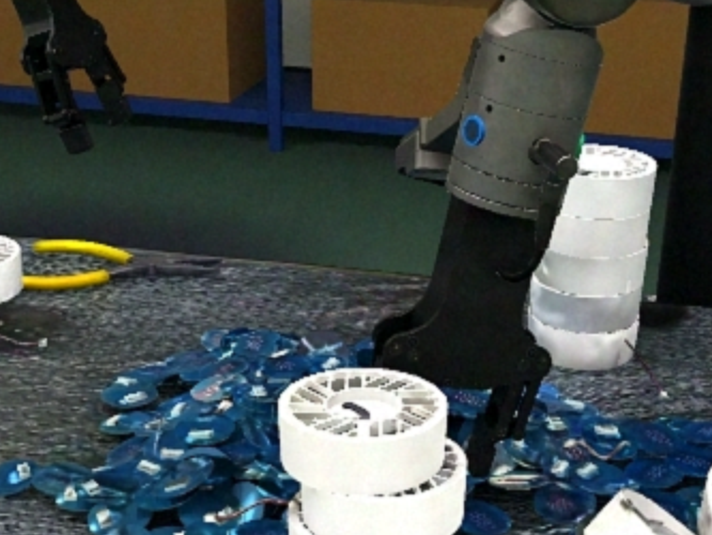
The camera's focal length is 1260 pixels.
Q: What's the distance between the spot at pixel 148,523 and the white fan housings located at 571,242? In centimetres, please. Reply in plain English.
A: I get 32.0 cm.
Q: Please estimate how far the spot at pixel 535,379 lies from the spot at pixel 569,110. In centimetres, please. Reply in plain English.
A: 14.5 cm
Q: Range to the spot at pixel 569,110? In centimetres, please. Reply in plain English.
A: It's about 57.2 cm away.
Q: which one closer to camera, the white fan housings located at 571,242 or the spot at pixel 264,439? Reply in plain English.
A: Going with the spot at pixel 264,439.
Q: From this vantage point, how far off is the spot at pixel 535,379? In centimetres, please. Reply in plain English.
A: Around 64.0 cm.
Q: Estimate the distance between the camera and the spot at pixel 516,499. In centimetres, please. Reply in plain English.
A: Somewhere near 68.6 cm.
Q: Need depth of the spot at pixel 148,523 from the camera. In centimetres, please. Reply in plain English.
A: Close to 66.5 cm.
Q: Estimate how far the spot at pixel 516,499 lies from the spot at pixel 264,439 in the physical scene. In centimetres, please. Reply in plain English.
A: Approximately 14.2 cm.
